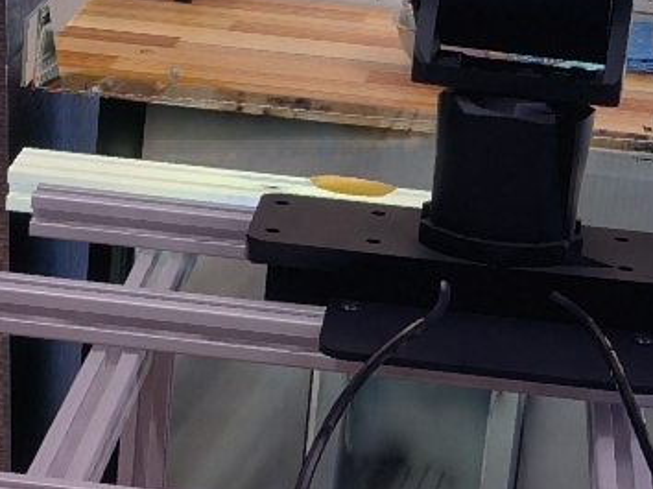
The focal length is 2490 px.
Estimate the distance between the camera and point (283,207). Answer in a sentence. -> Its depth is about 1.02 m.
So how far away from us is point (279,135) in this picture? Answer in a sentence. -> It's 1.29 m away.
what is distance of point (78,353) to the camera
Answer in a sentence. -> It's about 1.72 m away.
Point (154,148) is further than point (600,233) by how much? Tell me briefly. -> by 0.28 m
Depth reading at point (574,183)? Answer in a sentence. -> It's 0.97 m away.
